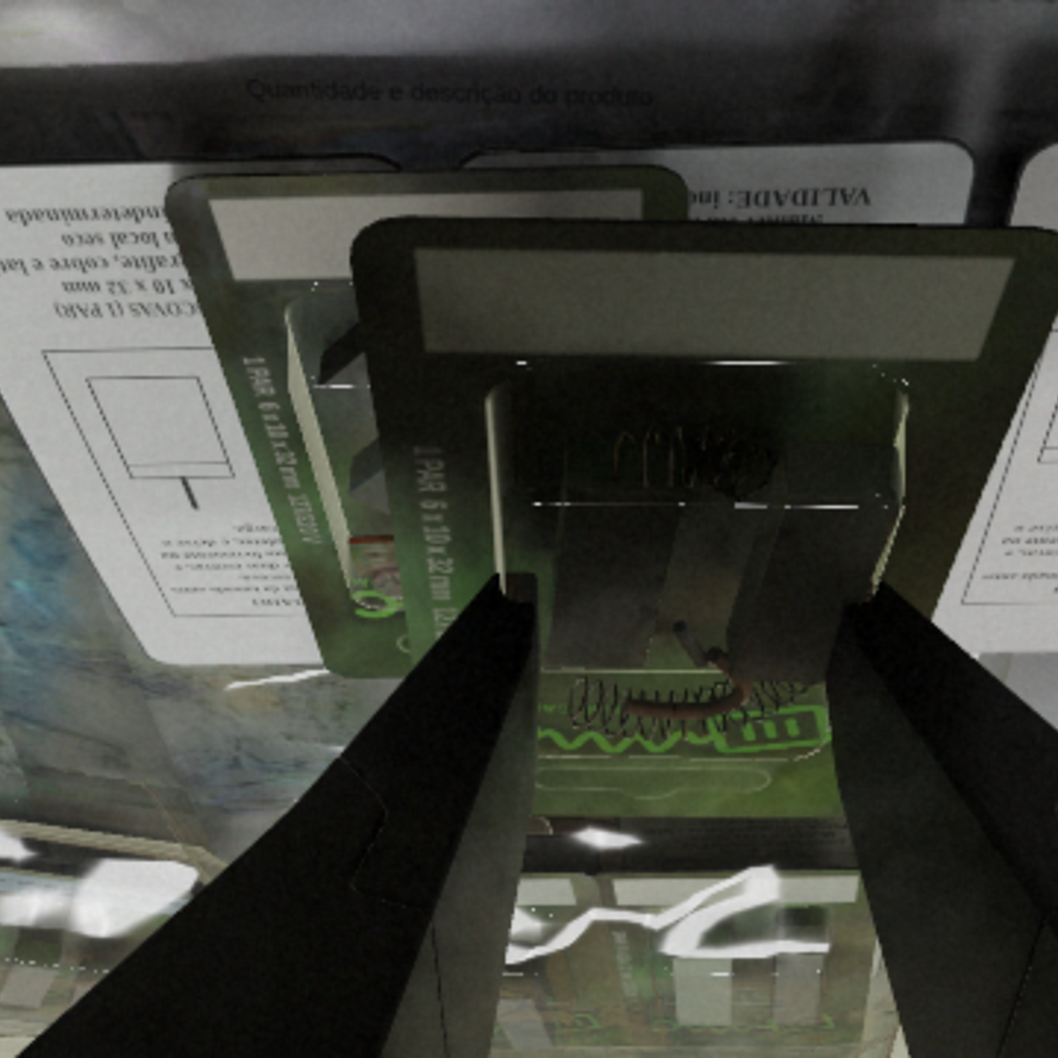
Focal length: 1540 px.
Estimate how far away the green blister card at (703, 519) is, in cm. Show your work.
True size ~ 5.5 cm
Opposite edges: (390, 514), (972, 524)
Size in pixels = sqrt((972 - 390)**2 + (524 - 514)**2) = 582 px
Depth = focal length * true size / size in pixels = 1540 * 5.5 / 582 = 14.6 cm
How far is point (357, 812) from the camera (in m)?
0.102
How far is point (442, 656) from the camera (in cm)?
12.4
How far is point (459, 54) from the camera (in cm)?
16.2
